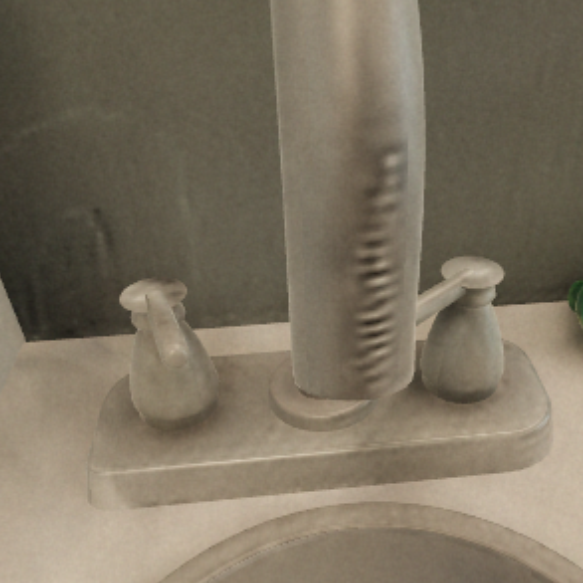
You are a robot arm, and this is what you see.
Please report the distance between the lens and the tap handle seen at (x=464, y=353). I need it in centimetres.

I'd estimate 20.3 cm.

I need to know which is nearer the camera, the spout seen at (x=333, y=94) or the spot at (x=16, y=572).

That's the spout seen at (x=333, y=94).

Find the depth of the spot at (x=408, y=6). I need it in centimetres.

It's about 8.8 cm away.

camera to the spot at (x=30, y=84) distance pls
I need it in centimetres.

Roughly 23.7 cm.

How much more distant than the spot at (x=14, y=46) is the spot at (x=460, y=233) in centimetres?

The spot at (x=460, y=233) sits 3.8 cm further back.

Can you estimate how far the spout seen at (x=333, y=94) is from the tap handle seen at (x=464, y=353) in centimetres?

About 13.6 cm apart.

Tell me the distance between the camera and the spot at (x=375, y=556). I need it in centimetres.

Maybe 19.0 cm.

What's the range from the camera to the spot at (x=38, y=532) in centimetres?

19.9 cm.

